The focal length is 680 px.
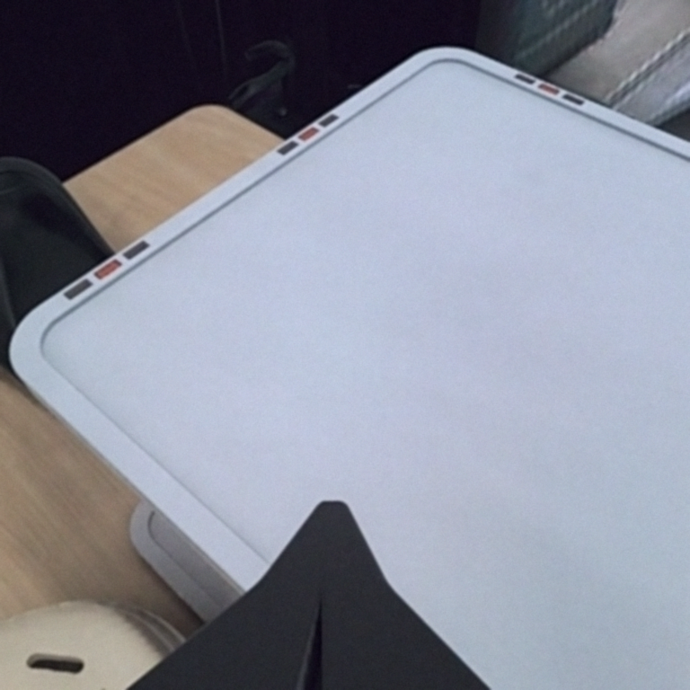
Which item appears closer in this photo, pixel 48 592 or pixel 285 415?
pixel 285 415

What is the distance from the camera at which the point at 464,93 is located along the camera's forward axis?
0.321 metres

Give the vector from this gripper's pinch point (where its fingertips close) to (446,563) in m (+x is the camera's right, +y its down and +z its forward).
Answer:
(0.030, 0.028, 0.071)

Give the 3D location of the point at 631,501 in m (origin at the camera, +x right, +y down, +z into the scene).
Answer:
(0.082, 0.045, 0.196)

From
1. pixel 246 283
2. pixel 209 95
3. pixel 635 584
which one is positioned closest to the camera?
pixel 635 584

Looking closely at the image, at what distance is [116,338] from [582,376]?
0.516 ft

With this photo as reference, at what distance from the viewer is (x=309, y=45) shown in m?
1.515

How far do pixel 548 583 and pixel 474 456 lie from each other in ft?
0.134

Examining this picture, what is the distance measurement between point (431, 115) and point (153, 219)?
0.283 meters

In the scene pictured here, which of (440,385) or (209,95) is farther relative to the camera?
(209,95)

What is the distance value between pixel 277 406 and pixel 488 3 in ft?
4.591

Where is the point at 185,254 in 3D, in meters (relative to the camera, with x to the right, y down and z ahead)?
(-0.061, -0.034, 0.258)

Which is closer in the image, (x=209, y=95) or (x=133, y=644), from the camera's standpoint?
(x=133, y=644)

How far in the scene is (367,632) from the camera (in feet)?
0.215

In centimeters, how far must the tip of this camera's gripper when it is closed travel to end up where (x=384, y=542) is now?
7.9

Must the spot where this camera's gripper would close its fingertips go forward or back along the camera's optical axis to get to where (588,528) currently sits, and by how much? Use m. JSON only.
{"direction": "forward", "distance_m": 0.077}

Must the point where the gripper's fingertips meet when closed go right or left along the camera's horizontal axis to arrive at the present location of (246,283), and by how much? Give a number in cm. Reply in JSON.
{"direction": "left", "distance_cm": 3.4}

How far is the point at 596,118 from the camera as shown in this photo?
306 millimetres

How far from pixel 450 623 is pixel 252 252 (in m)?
0.149

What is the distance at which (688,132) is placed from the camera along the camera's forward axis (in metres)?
1.614

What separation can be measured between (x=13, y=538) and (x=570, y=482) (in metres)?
0.305

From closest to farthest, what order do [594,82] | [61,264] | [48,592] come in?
[48,592] → [61,264] → [594,82]

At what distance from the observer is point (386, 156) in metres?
0.293

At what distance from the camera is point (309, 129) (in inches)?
11.91

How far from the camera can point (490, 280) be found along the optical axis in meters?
0.249

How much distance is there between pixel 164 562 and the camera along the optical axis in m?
0.346

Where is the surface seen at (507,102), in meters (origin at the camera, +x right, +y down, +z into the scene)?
(0.076, -0.113, 0.317)
